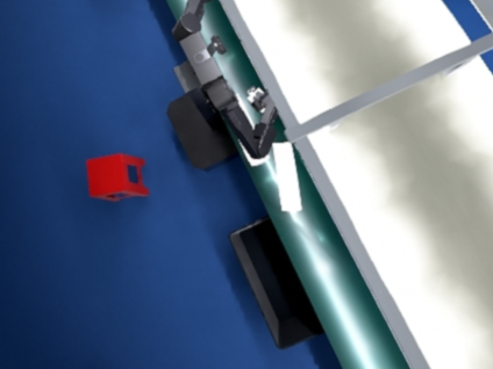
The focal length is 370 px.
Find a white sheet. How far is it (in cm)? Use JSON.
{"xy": [283, 169], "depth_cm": 217.2}
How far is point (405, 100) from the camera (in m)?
1.29
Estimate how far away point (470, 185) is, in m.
1.21
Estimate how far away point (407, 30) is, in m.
1.33
